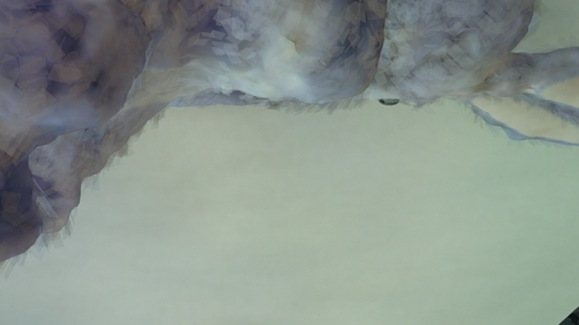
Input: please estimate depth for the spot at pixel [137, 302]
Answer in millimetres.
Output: Roughly 469 mm
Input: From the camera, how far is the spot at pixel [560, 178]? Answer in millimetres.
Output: Roughly 446 mm
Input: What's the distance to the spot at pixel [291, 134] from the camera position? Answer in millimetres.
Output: Roughly 338 mm
